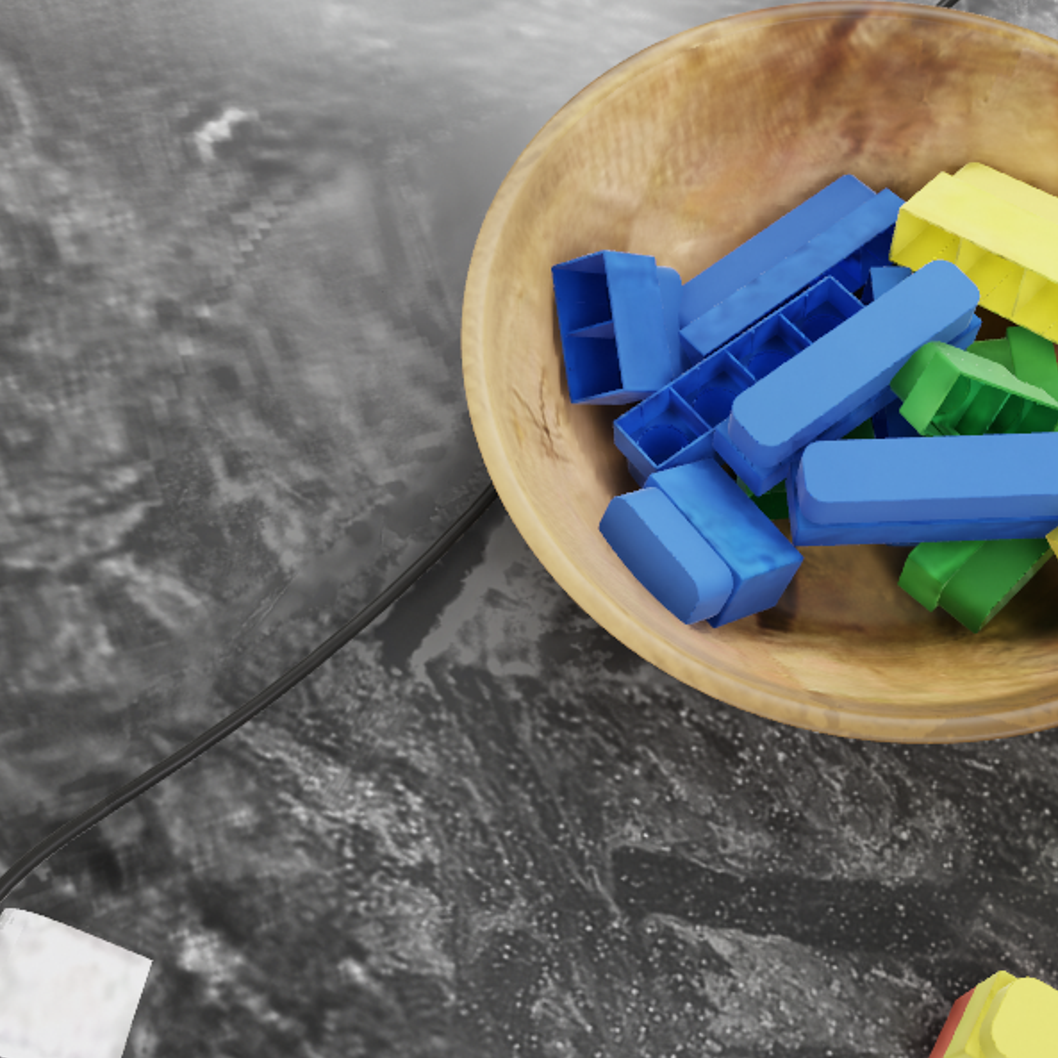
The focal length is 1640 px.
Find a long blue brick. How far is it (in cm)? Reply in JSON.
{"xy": [814, 388], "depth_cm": 68.5}
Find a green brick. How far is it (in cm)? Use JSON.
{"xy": [966, 580], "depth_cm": 68.4}
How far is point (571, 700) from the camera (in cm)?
70.2
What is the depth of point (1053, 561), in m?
0.713
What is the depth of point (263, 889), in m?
0.670
